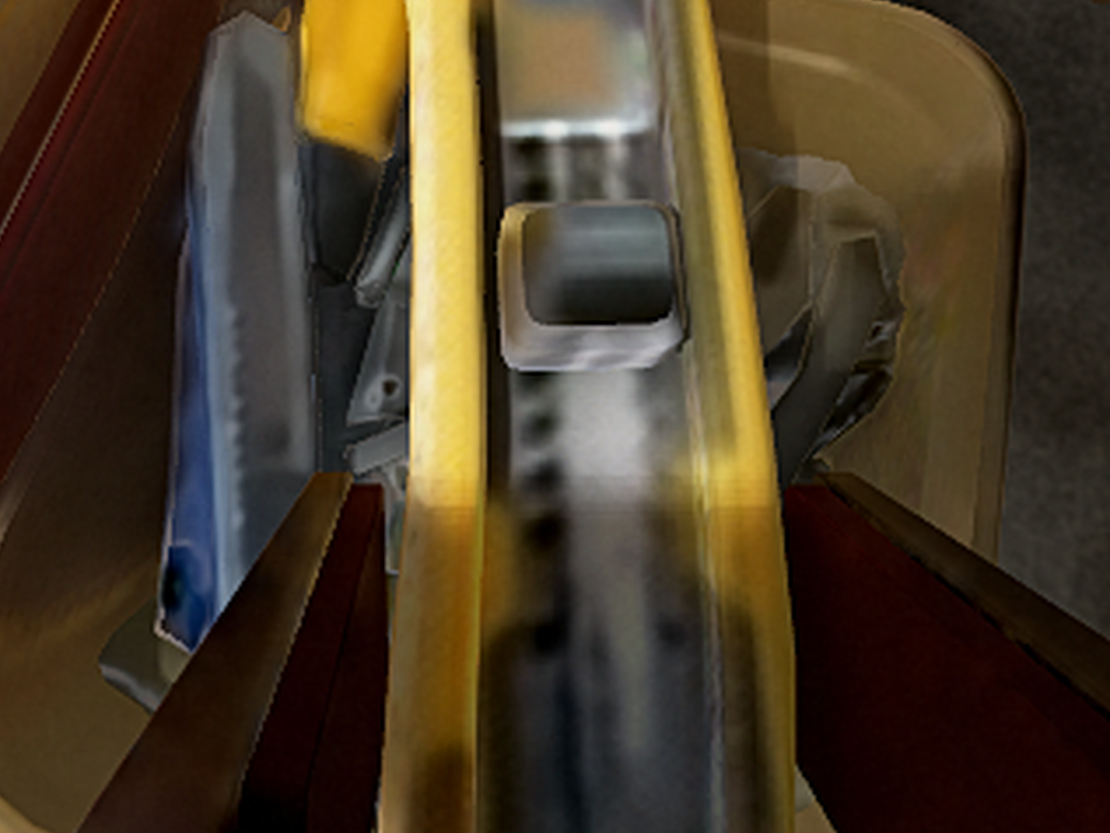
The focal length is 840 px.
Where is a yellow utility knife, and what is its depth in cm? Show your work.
Pixel: (649, 764)
Endpoints: (409, 418), (770, 418)
Size in the image = 770 - 409 = 361 px
True size ≈ 3.2 cm
Depth = focal length × true size / size in the image = 840 × 3.2 / 361 = 7.4 cm
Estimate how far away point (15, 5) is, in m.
0.13
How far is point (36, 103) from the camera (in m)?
0.13
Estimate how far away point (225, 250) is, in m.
0.16
